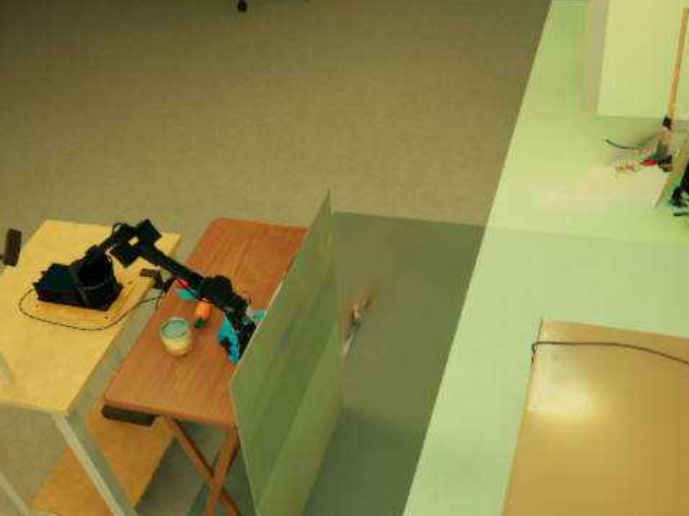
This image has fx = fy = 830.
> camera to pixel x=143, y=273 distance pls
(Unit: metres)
2.07 m
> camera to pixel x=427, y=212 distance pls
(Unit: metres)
3.19 m
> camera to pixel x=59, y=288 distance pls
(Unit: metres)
1.99 m
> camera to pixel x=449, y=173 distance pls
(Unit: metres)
3.35 m
